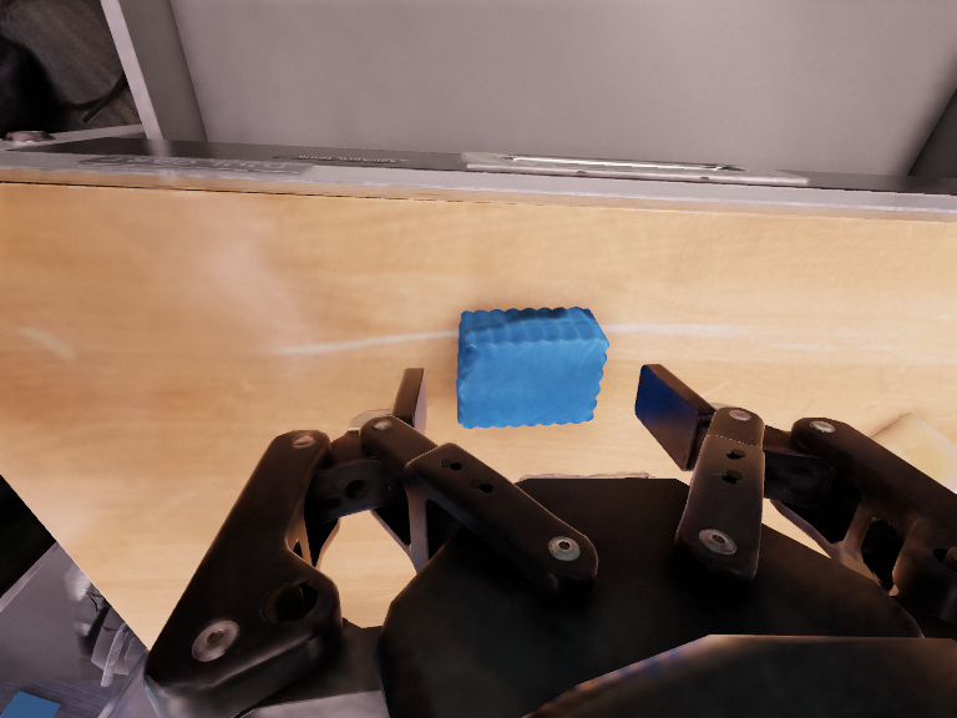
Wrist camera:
* **the bright blue sponge at (548, 355) depth from viewpoint:** 0.171 m
* **the bright blue sponge at (548, 355) span across:** 0.062 m
